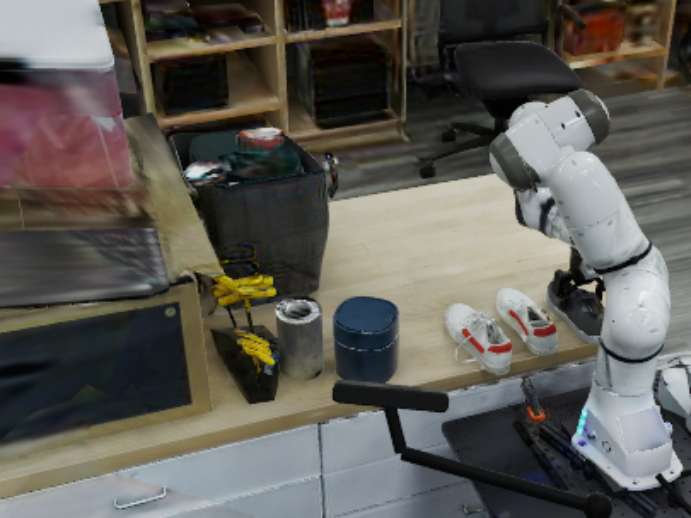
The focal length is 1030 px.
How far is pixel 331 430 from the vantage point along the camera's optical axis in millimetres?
2172

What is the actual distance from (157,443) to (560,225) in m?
0.932

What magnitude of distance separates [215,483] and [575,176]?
1.000m

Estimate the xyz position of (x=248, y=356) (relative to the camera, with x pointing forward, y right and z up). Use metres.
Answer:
(2.208, -0.206, -0.209)

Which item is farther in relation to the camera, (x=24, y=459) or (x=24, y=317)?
(x=24, y=459)

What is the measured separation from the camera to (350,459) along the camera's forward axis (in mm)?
2233

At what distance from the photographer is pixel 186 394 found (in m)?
2.083

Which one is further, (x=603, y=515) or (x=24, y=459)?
(x=24, y=459)

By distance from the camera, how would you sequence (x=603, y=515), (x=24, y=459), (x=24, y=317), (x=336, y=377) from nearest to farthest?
(x=603, y=515), (x=24, y=317), (x=24, y=459), (x=336, y=377)

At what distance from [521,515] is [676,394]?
1.390 ft

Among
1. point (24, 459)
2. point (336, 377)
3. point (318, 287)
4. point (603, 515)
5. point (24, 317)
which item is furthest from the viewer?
point (318, 287)

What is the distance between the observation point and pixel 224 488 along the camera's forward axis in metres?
2.166

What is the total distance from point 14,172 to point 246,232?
19.97 inches

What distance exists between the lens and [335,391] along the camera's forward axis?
60.59 inches

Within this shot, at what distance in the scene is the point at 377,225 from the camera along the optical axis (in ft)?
8.993

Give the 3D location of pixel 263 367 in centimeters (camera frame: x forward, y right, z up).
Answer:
(218.4, -17.1, -22.8)

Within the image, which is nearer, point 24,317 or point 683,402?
point 24,317

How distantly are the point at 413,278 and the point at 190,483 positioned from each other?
747 mm

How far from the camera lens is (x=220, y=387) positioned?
7.205ft

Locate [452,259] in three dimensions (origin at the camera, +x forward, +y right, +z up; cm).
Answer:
(259.3, 27.2, -0.2)

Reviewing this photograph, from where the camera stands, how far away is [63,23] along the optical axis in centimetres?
225.6

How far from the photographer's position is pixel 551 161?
173.4 cm

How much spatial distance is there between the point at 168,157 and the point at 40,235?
1.264 feet
